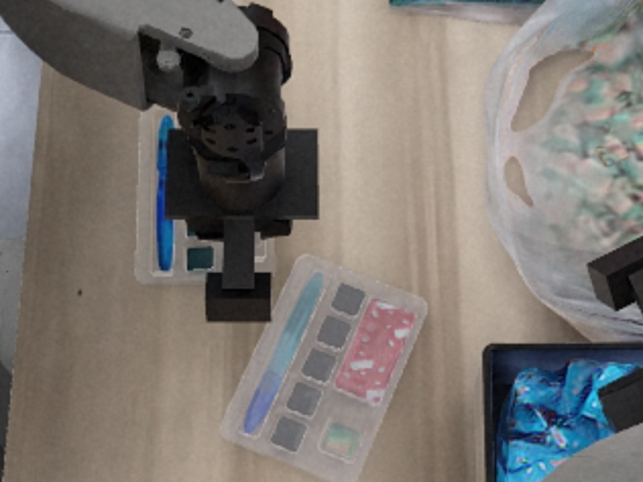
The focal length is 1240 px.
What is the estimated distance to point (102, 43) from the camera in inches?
27.54

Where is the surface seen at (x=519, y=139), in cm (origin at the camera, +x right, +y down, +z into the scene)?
(15.6, -8.0, 97.5)

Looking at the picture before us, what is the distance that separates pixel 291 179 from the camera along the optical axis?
82.9 cm

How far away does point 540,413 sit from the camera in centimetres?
81.6

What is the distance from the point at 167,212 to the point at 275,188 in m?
0.073

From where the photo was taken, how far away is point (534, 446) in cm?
80.9

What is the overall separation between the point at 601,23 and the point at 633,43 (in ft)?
0.101

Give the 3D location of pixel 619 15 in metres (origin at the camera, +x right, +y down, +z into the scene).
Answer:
(0.239, -0.181, 0.995)

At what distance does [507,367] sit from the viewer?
2.807 feet

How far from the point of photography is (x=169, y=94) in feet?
2.480

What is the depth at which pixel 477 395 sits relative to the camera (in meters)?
0.869

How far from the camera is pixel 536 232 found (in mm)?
931

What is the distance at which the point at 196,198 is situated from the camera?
0.823 metres

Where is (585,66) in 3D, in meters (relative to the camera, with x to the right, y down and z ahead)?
(0.212, -0.141, 0.998)
